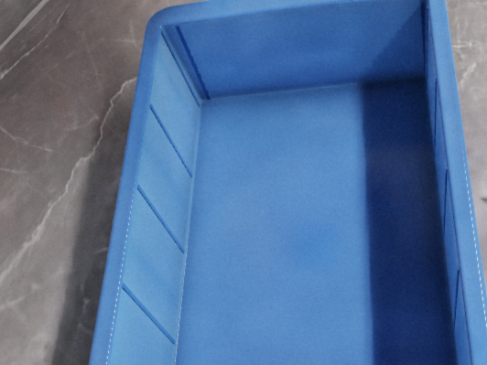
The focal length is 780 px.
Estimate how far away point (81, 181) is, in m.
0.383
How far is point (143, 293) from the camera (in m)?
0.294
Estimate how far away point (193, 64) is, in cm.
37.0
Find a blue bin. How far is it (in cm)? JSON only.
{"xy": [252, 165], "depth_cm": 36.5}
